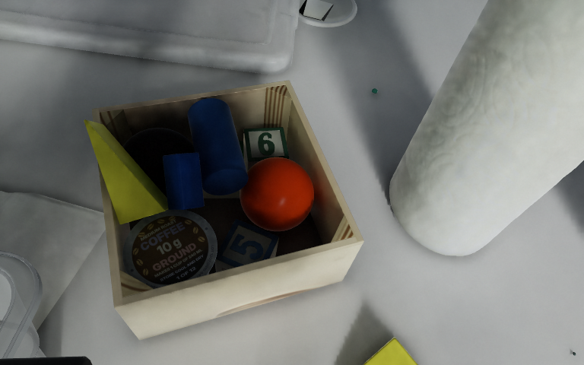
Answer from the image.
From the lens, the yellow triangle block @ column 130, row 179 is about 22.8 cm away.
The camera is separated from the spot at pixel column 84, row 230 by 28.1 cm.
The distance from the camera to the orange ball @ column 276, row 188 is 25.7 cm.
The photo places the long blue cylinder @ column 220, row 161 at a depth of 24.9 cm.
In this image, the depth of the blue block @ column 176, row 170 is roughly 23.3 cm.
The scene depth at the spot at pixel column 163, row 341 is 25.0 cm.
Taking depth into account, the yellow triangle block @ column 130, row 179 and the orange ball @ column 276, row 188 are 8.4 cm apart.
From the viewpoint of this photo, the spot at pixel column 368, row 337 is 26.5 cm away.
